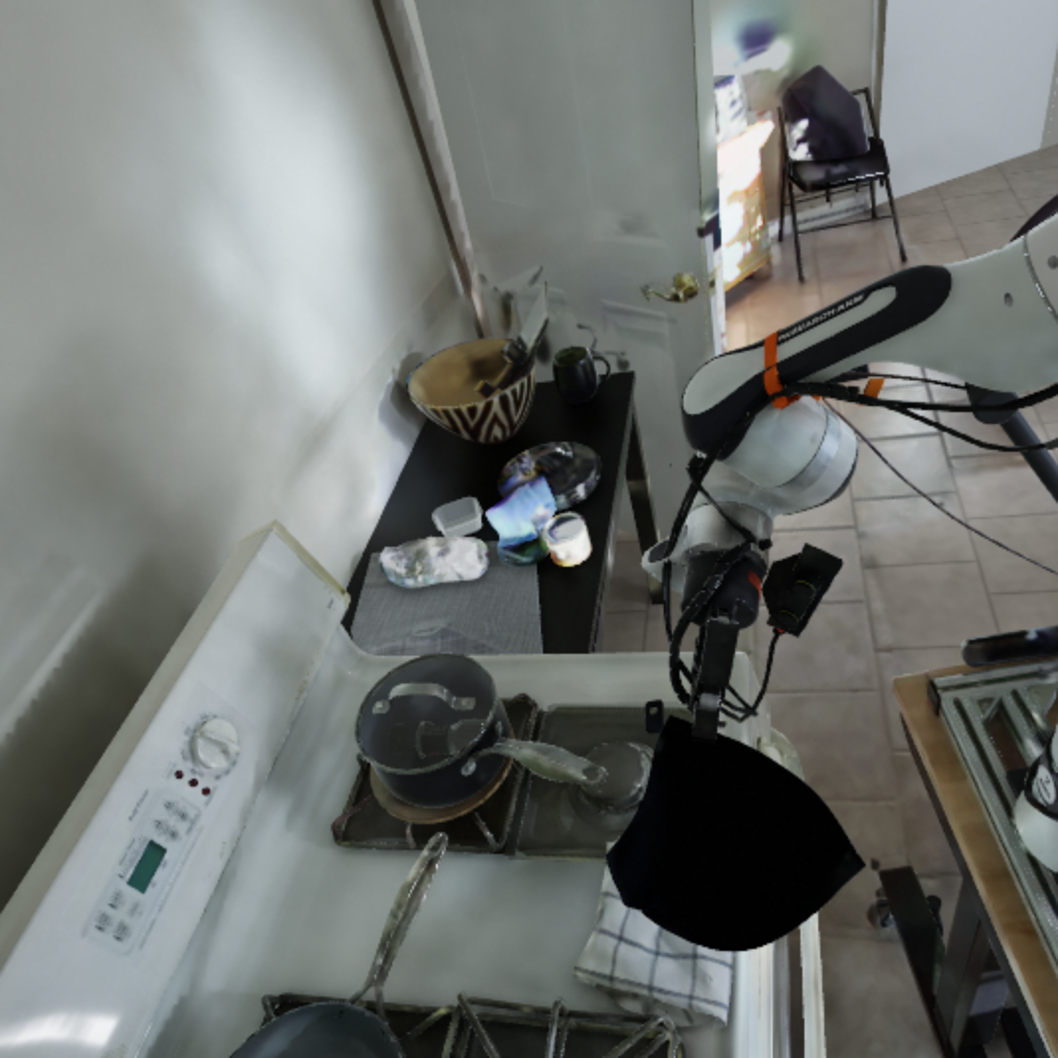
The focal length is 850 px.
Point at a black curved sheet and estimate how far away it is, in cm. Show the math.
Pixel: (751, 843)
Edges: (677, 934), (770, 756)
Size in the image = √((770 - 677)² + (934 - 756)²) = 201 px
Actual size ≈ 16.8 cm
Depth = focal length · actual size / size in the image = 850 · 16.8 / 201 = 71.0 cm
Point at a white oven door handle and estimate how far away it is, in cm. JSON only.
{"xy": [813, 977], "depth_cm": 92.9}
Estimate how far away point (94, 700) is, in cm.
104.3
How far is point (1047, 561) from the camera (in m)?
2.298
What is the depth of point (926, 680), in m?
1.236
